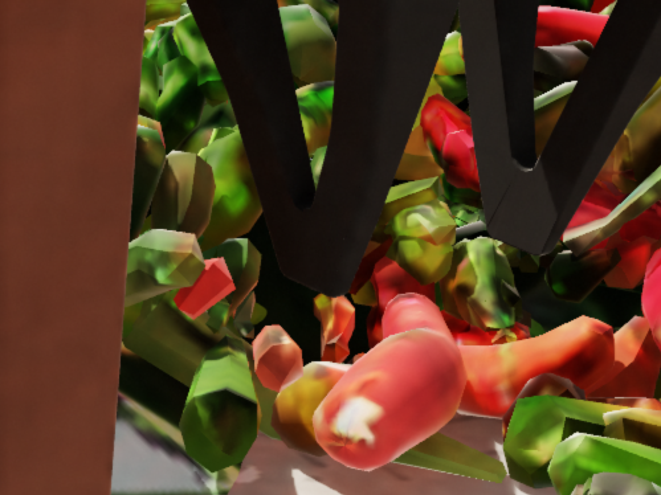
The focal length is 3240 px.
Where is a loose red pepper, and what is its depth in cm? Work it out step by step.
Pixel: (425, 388)
Endpoints: (359, 358), (460, 400)
Apparent size = √((460 - 359)² + (400 - 358)²) = 109 px
Real size ≈ 2.6 cm
Depth = focal length · real size / apparent size = 3240 · 2.6 / 109 = 77.3 cm
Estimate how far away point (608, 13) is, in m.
0.882
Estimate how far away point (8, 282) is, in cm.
49.0
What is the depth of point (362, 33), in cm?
51.2
